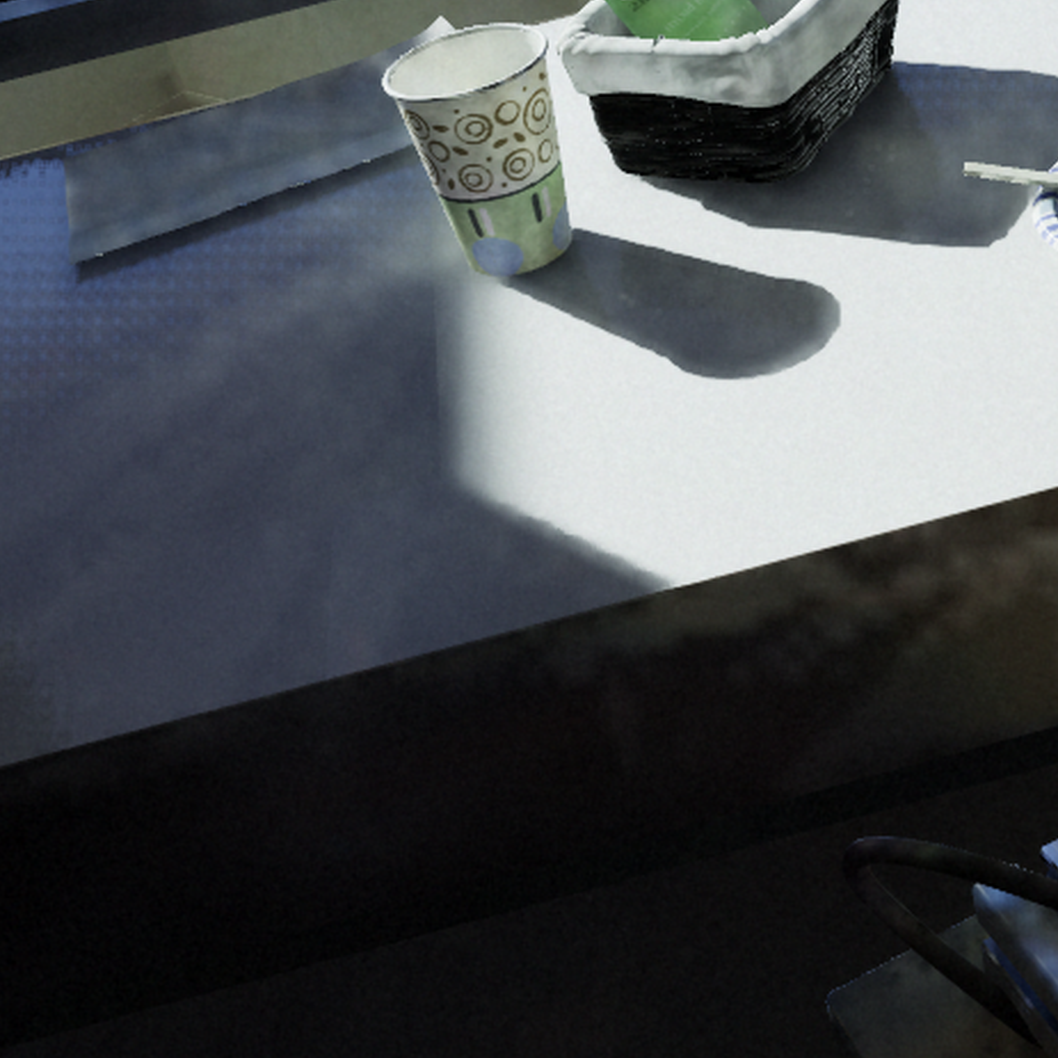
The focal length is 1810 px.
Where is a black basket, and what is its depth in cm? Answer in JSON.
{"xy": [702, 110], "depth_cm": 99.1}
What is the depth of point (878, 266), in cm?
90.5
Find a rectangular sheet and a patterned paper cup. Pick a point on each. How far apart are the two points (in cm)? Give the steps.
Rectangular sheet: pixel (305, 110), depth ≈ 121.9 cm
Patterned paper cup: pixel (497, 195), depth ≈ 94.0 cm
Gap across the image ≈ 18.4 cm
Depth gap = 121.9 - 94.0 = 27.9 cm
Straight-line distance = √(gap across the image² + depth gap²) = √(18.4² + 27.9²) = 33.4 cm
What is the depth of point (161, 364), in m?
0.967
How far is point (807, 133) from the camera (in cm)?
100.7
